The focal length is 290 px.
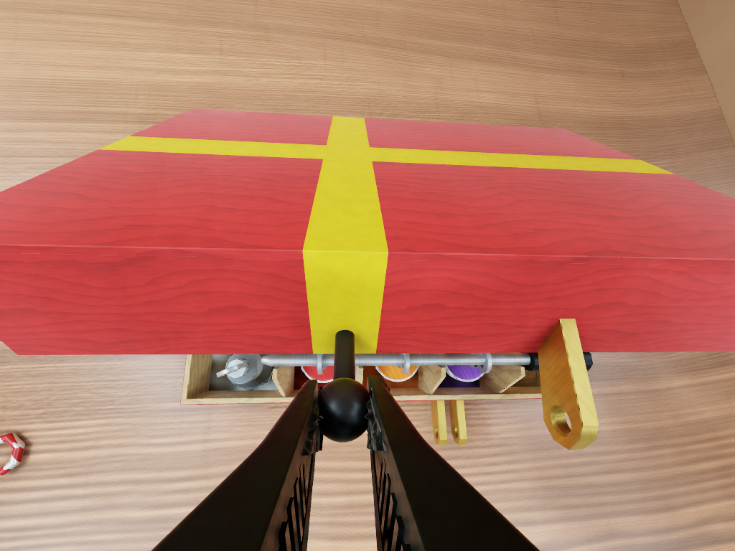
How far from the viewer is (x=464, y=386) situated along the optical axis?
0.253 meters

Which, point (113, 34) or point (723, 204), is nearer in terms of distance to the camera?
point (723, 204)

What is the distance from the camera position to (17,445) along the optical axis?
0.221 meters

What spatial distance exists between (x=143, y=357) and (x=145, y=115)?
0.801ft

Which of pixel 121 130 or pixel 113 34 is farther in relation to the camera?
pixel 113 34

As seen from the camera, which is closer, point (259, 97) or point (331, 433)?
point (331, 433)

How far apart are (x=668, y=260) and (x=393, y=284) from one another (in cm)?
8.5

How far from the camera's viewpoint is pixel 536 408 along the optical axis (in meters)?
0.261

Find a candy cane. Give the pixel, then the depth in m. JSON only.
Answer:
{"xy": [19, 444], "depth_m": 0.221}

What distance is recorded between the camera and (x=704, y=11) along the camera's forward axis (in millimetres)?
368

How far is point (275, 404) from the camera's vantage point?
0.246 metres

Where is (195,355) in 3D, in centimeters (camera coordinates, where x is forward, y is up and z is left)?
(21.6, -6.0, 12.9)

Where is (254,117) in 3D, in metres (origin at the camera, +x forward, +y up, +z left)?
(0.203, 0.112, 0.080)

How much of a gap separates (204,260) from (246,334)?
0.032 meters

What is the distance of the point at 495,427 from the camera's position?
0.255 meters

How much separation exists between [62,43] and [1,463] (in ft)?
1.335

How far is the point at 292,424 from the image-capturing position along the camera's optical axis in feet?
0.209

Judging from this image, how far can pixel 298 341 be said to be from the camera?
105 millimetres
